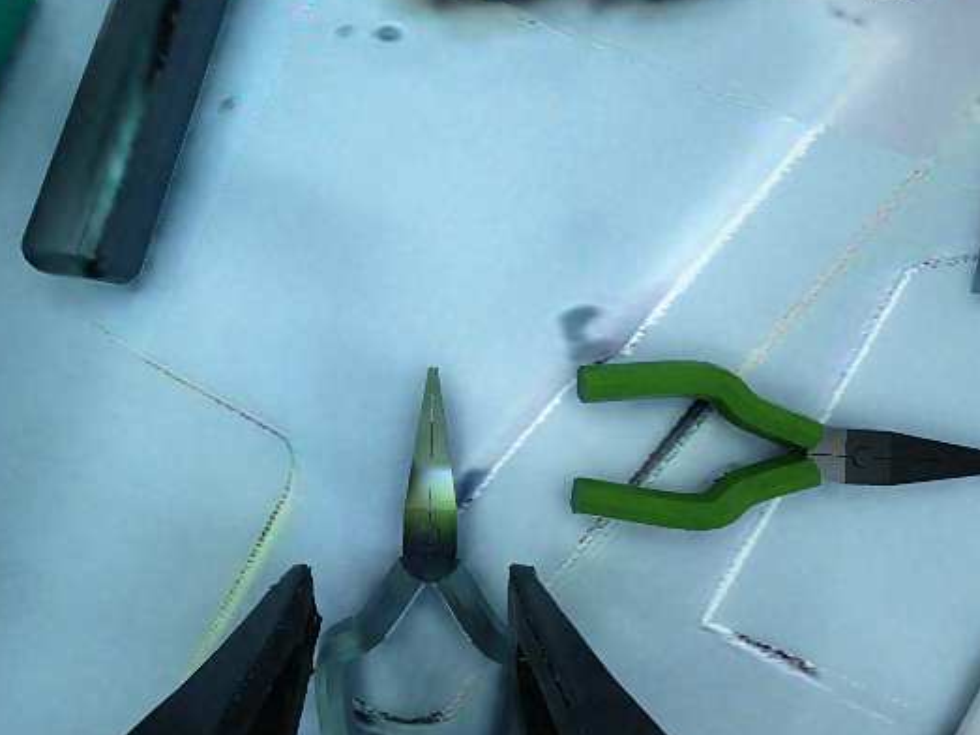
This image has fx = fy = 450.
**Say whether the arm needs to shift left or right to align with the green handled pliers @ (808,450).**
Right

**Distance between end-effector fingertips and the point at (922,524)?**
12.6 cm

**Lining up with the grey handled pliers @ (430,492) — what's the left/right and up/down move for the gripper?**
0.4 cm to the right; 1.1 cm up

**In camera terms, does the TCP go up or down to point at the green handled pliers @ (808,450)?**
Up

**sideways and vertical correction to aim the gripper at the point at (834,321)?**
10.4 cm to the right; 4.7 cm up

